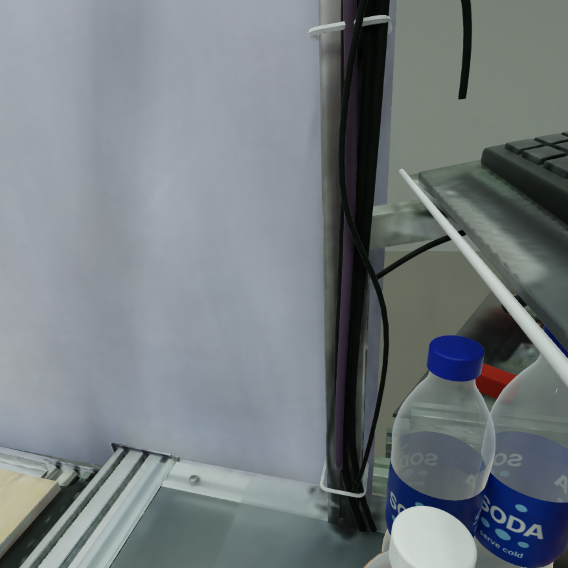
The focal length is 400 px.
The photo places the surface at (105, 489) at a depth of 16.6in.
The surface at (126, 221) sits 14.3in from the camera.
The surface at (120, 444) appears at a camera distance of 19.0in.
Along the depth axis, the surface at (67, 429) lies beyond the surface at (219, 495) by 3.8in.
